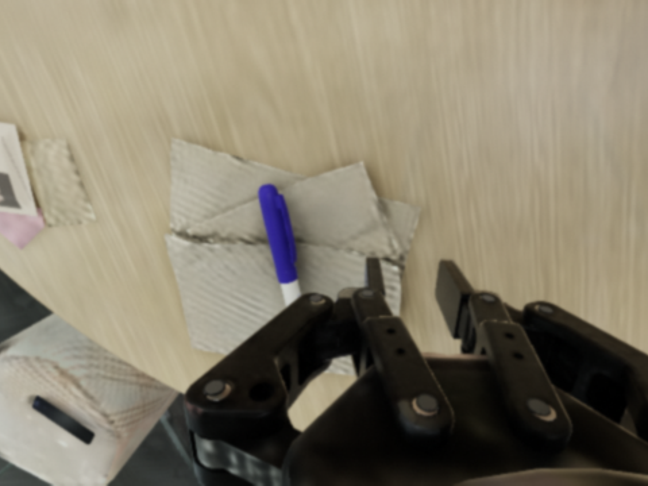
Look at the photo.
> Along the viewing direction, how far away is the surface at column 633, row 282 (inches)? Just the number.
7.2
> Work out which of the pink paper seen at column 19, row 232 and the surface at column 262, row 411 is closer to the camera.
surface at column 262, row 411
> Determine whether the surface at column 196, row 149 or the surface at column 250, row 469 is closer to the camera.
surface at column 250, row 469
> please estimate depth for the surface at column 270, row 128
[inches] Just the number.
8.1
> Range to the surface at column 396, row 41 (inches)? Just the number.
6.8
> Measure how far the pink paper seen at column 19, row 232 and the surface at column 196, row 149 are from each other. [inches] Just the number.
6.8
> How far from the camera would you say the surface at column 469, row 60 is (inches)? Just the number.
6.6
